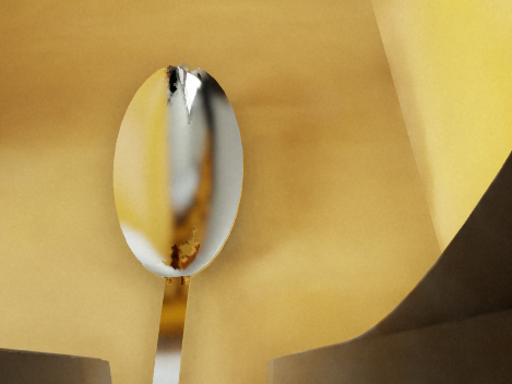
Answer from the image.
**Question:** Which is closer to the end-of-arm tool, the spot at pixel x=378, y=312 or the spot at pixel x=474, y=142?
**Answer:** Comparing the spot at pixel x=378, y=312 with the spot at pixel x=474, y=142, the fingertips are nearer to the spot at pixel x=378, y=312.

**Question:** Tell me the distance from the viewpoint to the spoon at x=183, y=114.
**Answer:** The estimated depth of the spoon at x=183, y=114 from the camera is 16 centimeters.

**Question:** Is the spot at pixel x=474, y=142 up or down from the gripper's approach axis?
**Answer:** To aim directly at the spot at pixel x=474, y=142, the end effector must shift, in its own frame, up.

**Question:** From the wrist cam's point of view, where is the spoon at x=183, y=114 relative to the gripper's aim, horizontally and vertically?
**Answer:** You point straight at the spoon at x=183, y=114 after moving 1 centimeter left and 3 centimeters up.

